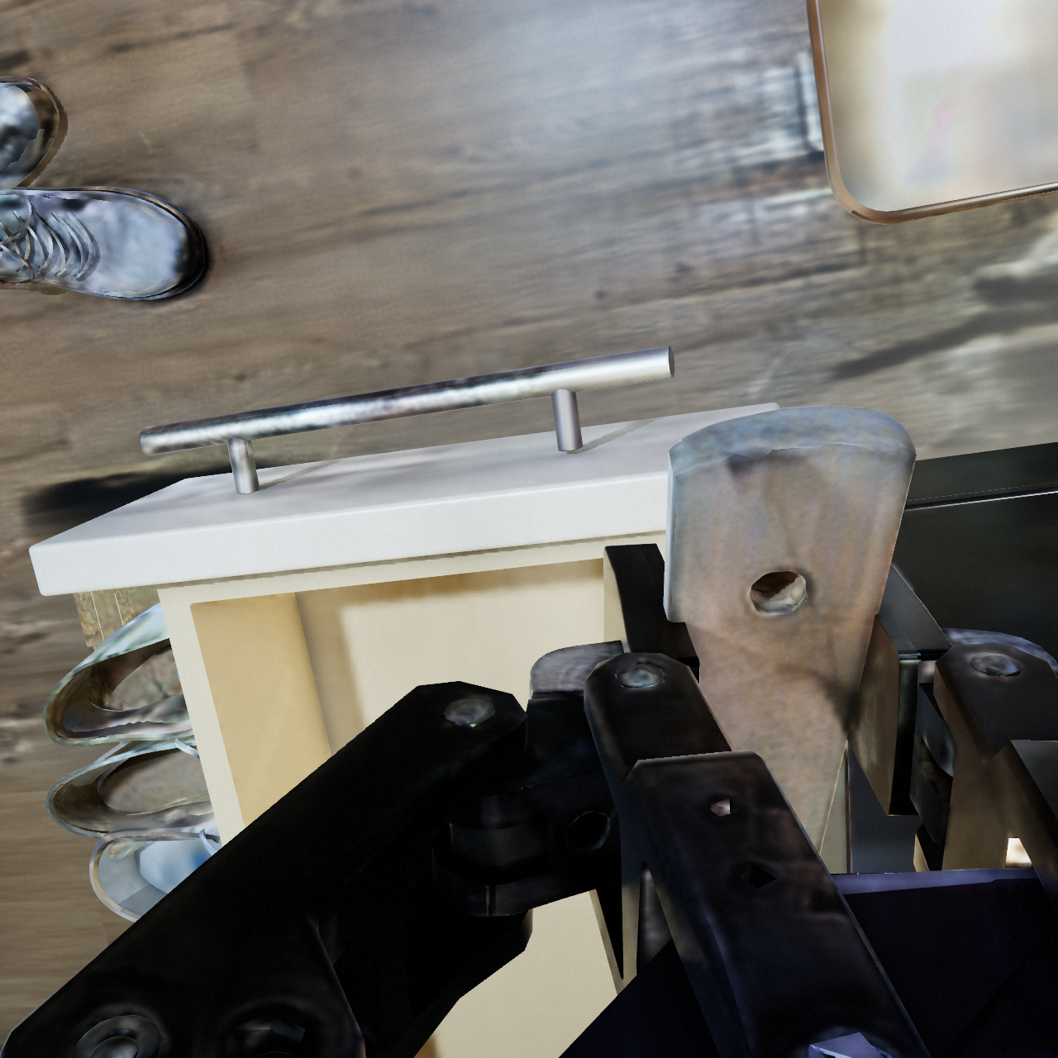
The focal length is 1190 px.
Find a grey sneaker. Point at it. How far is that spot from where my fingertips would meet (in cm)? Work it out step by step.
Where the fingertips would meet: pixel (731, 607), depth ~ 17.1 cm
Grey sneaker: pixel (115, 251), depth ~ 120.8 cm
Ahead = object depth - fingertip depth = 120.8 - 17.1 = 103.7 cm
Right of the fingertips ~ -44.7 cm
Down from the fingertips ~ -29.2 cm
Distance = sqrt(ahead**2 + right**2 + down**2) = sqrt(103.7**2 + (-44.7)**2 + (-29.2)**2) = 116.6 cm
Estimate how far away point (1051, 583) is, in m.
0.68
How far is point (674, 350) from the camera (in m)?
1.16
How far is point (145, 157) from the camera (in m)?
1.24
